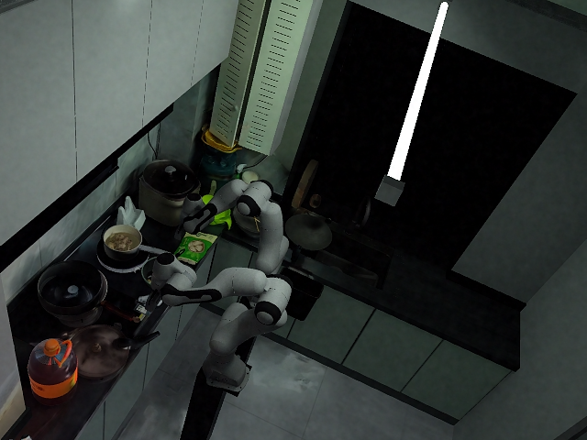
### Less than 800 centimeters between the lens and the cupboard door seen at 434,386? (Y/N)
Y

### depth from camera for the saucepan seen at 127,256
264 centimeters

### what is distance of point 62,294 to the camera
236 centimeters

### Compute the depth of point 187,221 in camera coordinates.
258 centimeters

### Can you estimate how far the saucepan seen at 127,256 is from the cupboard door seen at 434,386?
205 centimeters

### Compute the depth of point 202,412 in camera coordinates.
260 centimeters

### Please determine how far apart point 113,419 and point 62,294 are.
73 centimeters

